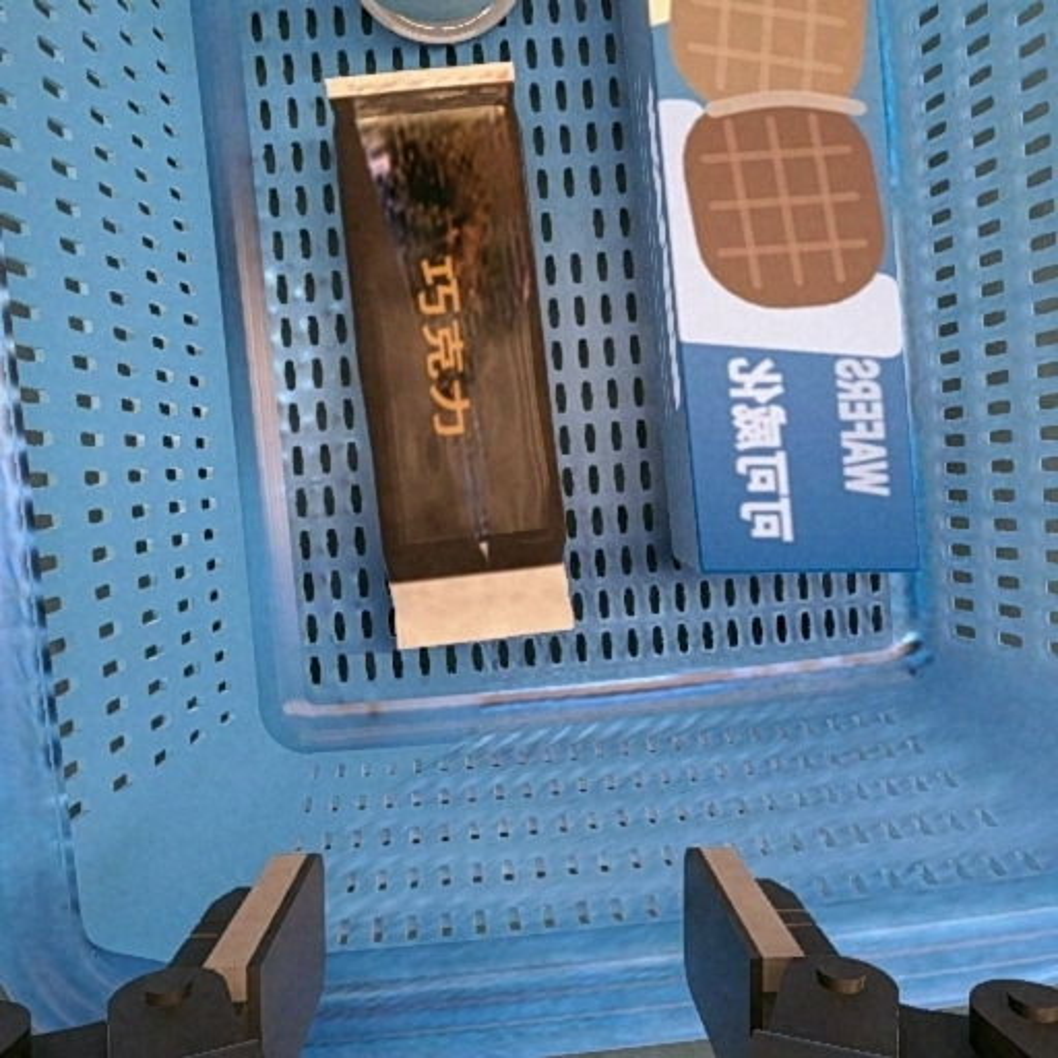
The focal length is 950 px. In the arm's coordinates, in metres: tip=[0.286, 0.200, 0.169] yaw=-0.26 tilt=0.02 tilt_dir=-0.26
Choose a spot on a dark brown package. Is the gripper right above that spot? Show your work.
Dark brown package: pixel (451, 308)
Going straight down, the gripper lands at: (494, 714)
Offset right in the picture ≈ -0.010 m
Offset up in the picture ≈ 0.108 m
Picture right, in the arm's axes = (cos(yaw), sin(yaw)) = (cos(-0.26), sin(-0.26)) = (0.966, -0.257)
Picture up, in the arm's axes = (-sin(yaw), cos(yaw)) = (0.257, 0.966)
Move = offset right × picture right + offset up × picture up = -0.010 × (0.966, -0.257) + 0.108 × (0.257, 0.966) = (0.018, 0.107) m
New position = tip + move = (0.286, 0.200) + (0.018, 0.107) = (0.304, 0.307) m
Distance to move = √(0.018² + 0.107²) = 0.109 m
Lined up (within 0.02 m)? 0.109 ≥ 0.02, so no
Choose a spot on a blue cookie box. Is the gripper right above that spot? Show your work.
Blue cookie box: pixel (767, 426)
Going straight down, the gripper lands at: (494, 714)
Offset right in the picture ≈ 0.065 m
Offset up in the picture ≈ 0.078 m
Picture right, in the arm's axes = (cos(yaw), sin(yaw)) = (cos(-0.26), sin(-0.26)) = (0.966, -0.257)
Picture up, in the arm's axes = (-sin(yaw), cos(yaw)) = (0.257, 0.966)
Move = offset right × picture right + offset up × picture up = 0.065 × (0.966, -0.257) + 0.078 × (0.257, 0.966) = (0.083, 0.059) m
New position = tip + move = (0.286, 0.200) + (0.083, 0.059) = (0.369, 0.259) m
Distance to move = √(0.083² + 0.059²) = 0.102 m
Lined up (within 0.02 m)? 0.102 ≥ 0.02, so no
